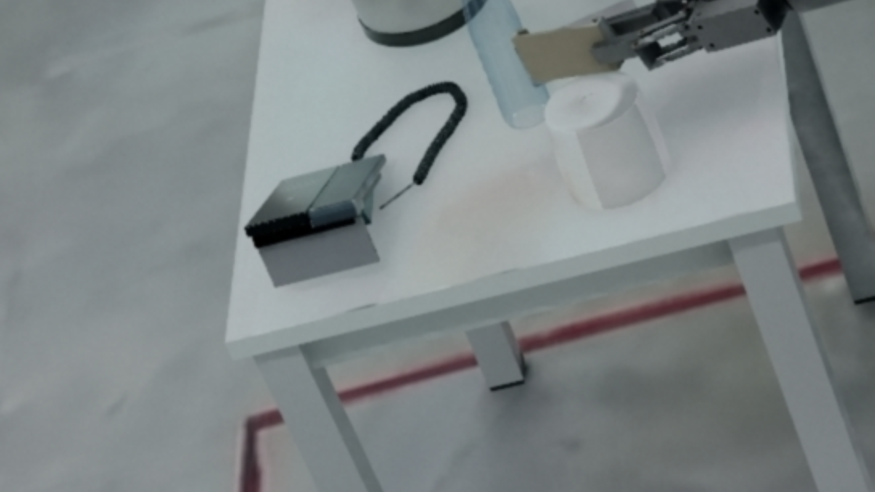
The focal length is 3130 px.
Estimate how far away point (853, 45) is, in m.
4.588
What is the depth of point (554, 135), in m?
3.155
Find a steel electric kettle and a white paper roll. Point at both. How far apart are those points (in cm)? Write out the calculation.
Steel electric kettle: at (404, 2), depth ≈ 350.1 cm
White paper roll: at (592, 119), depth ≈ 313.3 cm
Gap across the image ≈ 23.0 cm
Depth gap = 350.1 - 313.3 = 36.8 cm
Total distance = √(gap across the image² + depth gap²) = √(23.0² + 36.8²) = 43.4 cm
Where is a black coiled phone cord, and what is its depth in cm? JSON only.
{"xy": [414, 95], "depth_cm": 344.5}
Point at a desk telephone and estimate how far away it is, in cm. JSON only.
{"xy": [280, 230], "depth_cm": 319.8}
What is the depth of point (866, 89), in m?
4.495
